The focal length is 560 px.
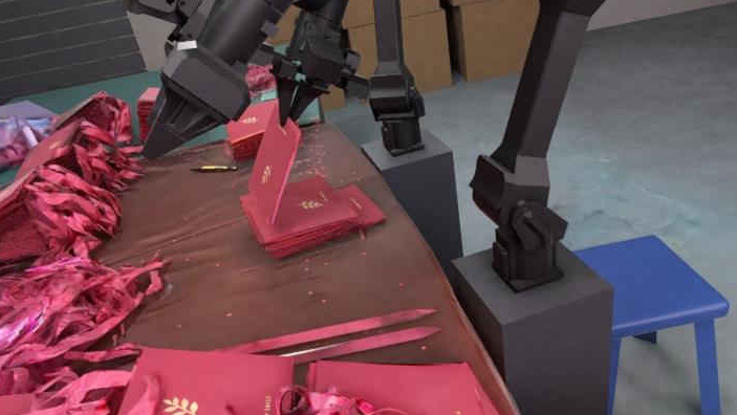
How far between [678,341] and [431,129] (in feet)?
4.96

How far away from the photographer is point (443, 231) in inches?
43.67

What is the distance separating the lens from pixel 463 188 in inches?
78.96

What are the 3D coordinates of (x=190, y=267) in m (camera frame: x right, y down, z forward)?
(-0.264, 0.089, 0.831)

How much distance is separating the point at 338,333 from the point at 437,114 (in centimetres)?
216.1

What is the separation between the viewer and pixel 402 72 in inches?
38.58

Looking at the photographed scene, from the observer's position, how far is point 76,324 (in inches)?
27.29

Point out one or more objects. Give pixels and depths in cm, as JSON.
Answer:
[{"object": "flat red packaging", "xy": [278, 159], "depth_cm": 77.6}]

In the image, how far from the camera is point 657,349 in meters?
1.22

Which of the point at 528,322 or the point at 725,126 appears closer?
the point at 528,322

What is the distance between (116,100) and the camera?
132.9cm

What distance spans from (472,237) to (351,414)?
4.333ft

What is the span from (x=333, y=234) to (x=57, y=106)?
1.42 meters

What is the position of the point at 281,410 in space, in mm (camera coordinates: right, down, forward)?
(-70, 162, 449)

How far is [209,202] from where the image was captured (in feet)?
3.33

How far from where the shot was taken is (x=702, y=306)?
926 millimetres

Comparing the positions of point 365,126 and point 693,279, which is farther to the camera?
point 365,126

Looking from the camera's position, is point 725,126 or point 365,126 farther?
point 365,126
